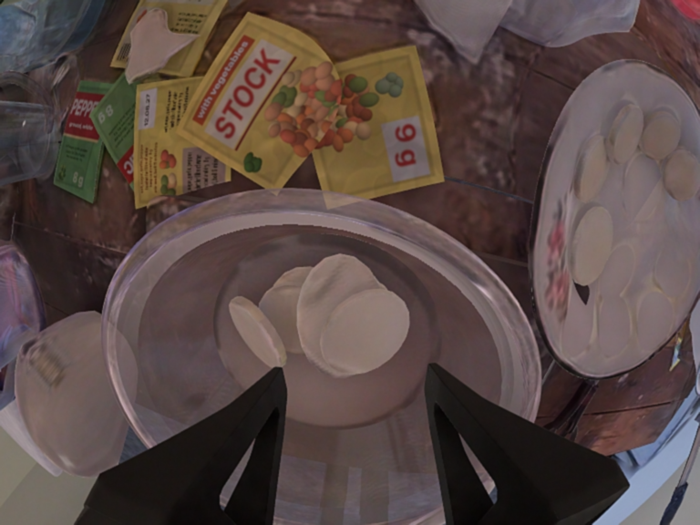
Measured from the camera, the slice at [593, 224] is 14.6 cm away.
In the real scene, pixel [513, 267] and the green sachet at [119, 135] are separated by 27.1 cm, point to point.
The depth of the yellow sachet at [183, 165] is 16.0 cm.
The image puts pixel [513, 267] at a depth of 16.0 cm.
The Euclidean distance from the yellow sachet at [183, 165] to the slice at [593, 224] measures 25.7 cm.
From the look of it, the green sachet at [119, 135] is 15.5 cm from the camera.
From the look of it, pixel [363, 103] is 14.7 cm from the camera.
